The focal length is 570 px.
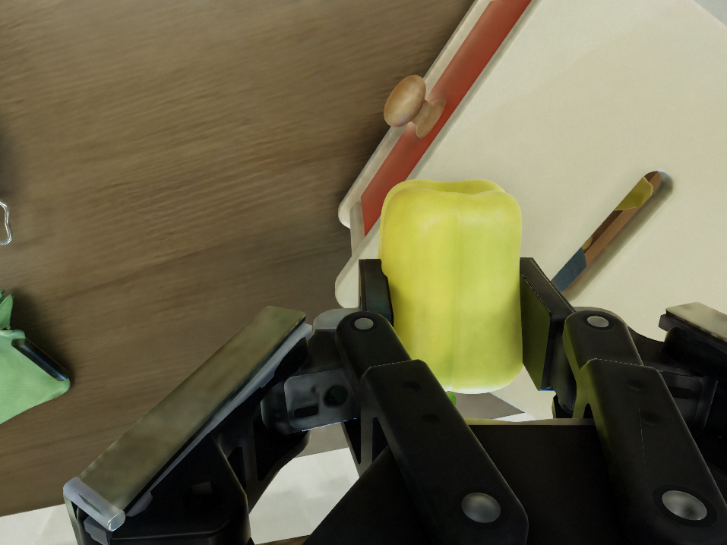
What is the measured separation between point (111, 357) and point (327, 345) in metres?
0.277

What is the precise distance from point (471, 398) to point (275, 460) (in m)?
0.278

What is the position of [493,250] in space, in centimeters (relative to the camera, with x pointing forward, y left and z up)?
(14.6, -3.2, 0.6)

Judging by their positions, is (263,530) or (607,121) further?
(263,530)

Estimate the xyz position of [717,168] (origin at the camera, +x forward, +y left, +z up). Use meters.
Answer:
(0.204, -0.121, 0.036)

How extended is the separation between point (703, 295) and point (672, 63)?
88mm

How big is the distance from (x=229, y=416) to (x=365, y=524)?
0.100 ft

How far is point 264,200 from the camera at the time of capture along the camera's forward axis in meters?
0.317

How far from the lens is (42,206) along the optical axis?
31.3 centimetres

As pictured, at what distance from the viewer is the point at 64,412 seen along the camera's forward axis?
37.2 cm

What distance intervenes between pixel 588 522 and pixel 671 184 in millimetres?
162

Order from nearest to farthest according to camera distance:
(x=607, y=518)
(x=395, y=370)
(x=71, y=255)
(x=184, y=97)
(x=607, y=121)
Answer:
(x=607, y=518) < (x=395, y=370) < (x=607, y=121) < (x=184, y=97) < (x=71, y=255)

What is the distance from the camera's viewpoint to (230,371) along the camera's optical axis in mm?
101

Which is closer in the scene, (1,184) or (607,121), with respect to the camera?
(607,121)

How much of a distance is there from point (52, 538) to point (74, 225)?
1.422 meters

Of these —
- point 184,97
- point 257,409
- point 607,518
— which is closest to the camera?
point 607,518

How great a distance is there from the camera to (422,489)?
7.7cm

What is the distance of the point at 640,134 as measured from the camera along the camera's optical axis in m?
0.199

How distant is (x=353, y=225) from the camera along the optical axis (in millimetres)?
281

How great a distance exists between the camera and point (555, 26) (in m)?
0.184

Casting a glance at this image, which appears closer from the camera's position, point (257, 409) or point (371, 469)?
point (371, 469)

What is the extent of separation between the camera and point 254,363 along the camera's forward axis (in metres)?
0.104

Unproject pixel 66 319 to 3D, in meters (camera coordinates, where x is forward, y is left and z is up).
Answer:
(0.343, 0.185, -0.030)
